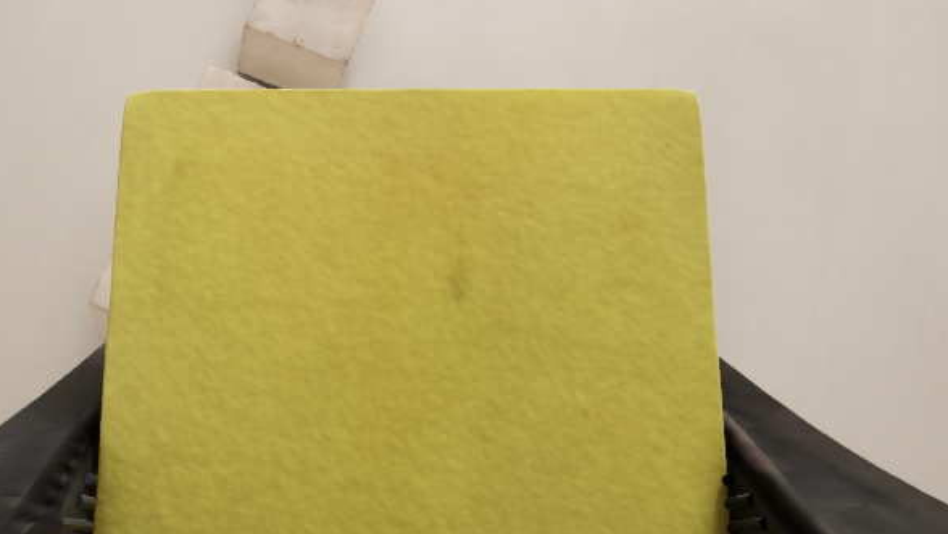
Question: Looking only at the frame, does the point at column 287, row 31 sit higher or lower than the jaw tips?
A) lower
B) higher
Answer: B)

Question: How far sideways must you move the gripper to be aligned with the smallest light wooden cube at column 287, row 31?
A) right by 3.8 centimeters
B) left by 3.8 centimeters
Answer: B)

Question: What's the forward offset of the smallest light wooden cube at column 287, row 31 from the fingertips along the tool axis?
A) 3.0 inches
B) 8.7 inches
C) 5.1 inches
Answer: B)

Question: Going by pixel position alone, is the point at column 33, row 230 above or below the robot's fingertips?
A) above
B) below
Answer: A)

